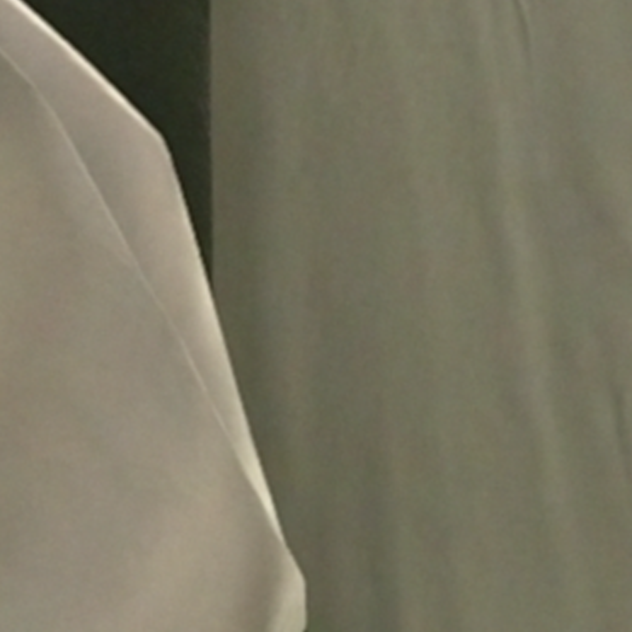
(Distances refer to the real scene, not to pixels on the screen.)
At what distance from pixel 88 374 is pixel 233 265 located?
0.079 m

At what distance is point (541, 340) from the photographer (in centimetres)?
24.1

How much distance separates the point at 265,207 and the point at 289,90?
0.025m

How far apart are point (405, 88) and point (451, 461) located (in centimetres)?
7.0

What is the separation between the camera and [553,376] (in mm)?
237

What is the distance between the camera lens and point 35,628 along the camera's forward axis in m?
0.143

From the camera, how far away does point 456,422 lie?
0.755 ft

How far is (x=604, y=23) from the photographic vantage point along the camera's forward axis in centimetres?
28.6

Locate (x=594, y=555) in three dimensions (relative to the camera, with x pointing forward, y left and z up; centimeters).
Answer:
(21.9, -3.5, -3.0)

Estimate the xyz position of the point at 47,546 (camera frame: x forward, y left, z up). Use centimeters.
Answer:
(14.9, 2.3, -1.9)

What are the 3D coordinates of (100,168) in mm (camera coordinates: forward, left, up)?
(218, 27, 18)

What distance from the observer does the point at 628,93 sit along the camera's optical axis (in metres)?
0.276

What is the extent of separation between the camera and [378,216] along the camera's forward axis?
0.252 m

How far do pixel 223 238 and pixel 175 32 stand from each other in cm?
3.2

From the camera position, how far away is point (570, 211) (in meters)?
0.257

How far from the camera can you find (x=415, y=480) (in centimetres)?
22.3

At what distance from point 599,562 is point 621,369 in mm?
32
